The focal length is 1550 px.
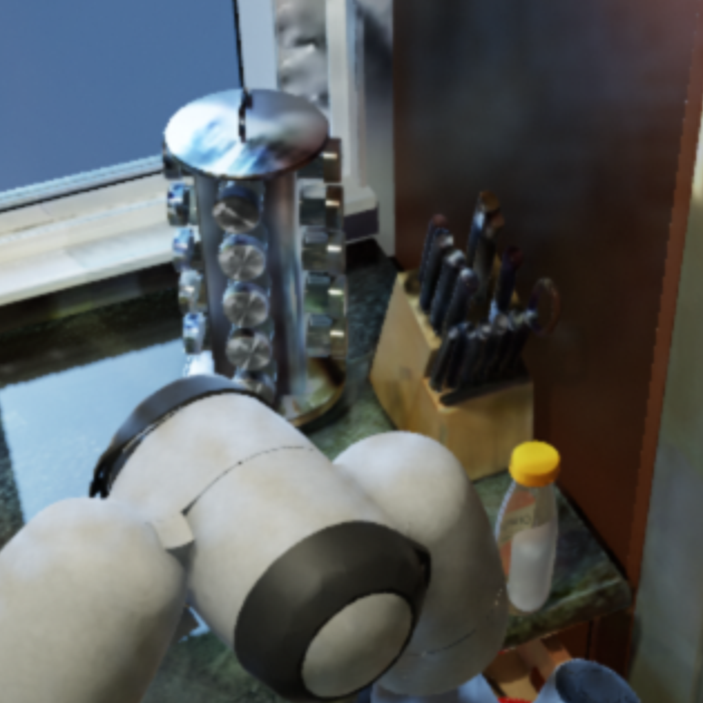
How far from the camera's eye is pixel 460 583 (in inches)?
35.85

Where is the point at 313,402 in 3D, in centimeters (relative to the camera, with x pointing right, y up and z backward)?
(-4.1, -5.6, -168.3)

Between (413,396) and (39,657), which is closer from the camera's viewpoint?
(39,657)

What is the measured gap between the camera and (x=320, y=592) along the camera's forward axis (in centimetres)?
77.1

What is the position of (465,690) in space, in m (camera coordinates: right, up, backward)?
(0.085, -0.254, -1.167)

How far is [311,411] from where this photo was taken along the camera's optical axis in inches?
65.93

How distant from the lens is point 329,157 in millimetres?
1521

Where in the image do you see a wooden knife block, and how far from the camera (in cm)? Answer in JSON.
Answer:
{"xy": [465, 342], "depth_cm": 146.2}

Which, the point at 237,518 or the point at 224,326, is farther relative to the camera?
the point at 224,326

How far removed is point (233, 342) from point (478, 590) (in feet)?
2.292

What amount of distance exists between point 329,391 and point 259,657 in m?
0.918

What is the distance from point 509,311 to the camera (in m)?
1.520

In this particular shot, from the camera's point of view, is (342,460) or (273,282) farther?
(273,282)

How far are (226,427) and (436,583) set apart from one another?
0.157 m

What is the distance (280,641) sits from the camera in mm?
774

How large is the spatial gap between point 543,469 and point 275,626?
61.6 centimetres

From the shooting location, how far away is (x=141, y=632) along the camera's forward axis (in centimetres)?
78.3

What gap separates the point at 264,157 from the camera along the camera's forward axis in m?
1.485
